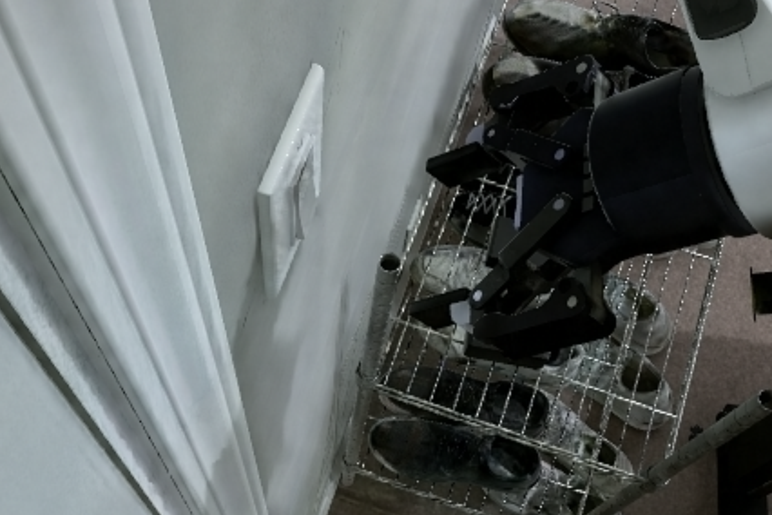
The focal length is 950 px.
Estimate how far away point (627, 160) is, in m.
0.389
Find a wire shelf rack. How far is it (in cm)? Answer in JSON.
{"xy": [370, 376], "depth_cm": 117.1}
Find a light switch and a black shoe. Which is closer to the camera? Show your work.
Light switch: pixel (307, 113), depth ≈ 46.7 cm
Black shoe: pixel (444, 443), depth ≈ 152.5 cm
Depths: 46.7 < 152.5
Closer to the camera: light switch
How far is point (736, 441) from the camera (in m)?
1.699
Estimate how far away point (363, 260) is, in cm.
106.4
